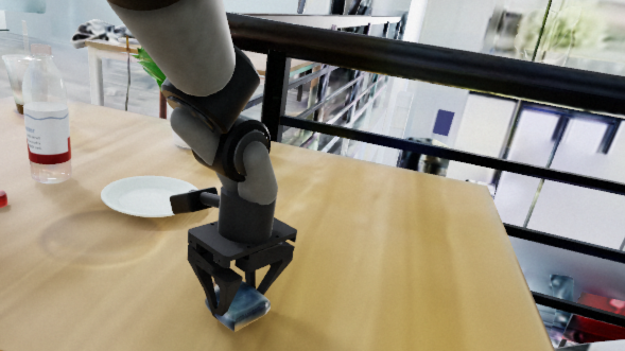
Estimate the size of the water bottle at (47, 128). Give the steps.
Physical size ≈ 21.3 cm
Endpoints: (41, 43), (51, 183)
Size in pixels = √((51 − 41)² + (183 − 43)²) = 140 px
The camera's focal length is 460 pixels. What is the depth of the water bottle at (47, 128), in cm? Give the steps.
Distance from the camera = focal length × physical size / size in pixels = 460 × 21.3 / 140 = 70.0 cm
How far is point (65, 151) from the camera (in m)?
0.737
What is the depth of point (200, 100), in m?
0.347
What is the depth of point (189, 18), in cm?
24.3
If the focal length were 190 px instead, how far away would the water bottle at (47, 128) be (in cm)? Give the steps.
Distance from the camera = focal length × physical size / size in pixels = 190 × 21.3 / 140 = 28.9 cm
